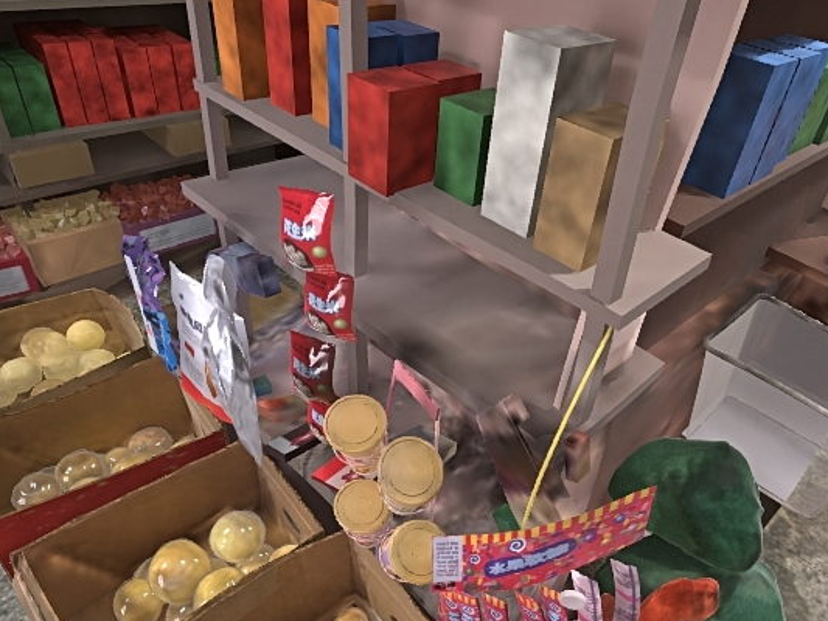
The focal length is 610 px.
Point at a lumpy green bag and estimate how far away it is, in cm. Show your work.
Position in the image: (712, 505)
Edge pixels: (669, 543), (729, 444)
Size in pixels = sqrt((729 - 669)^2 + (543 - 444)^2) = 116 px
True size: about 23.8 cm
Depth = focal length * true size / size in pixels = 610 * 23.8 / 116 = 125.2 cm
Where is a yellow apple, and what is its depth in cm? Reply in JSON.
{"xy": [132, 596], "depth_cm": 109.1}
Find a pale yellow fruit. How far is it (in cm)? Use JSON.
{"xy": [41, 345], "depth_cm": 143.6}
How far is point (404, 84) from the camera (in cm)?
75.1
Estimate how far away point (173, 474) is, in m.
1.12
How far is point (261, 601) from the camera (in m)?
1.03
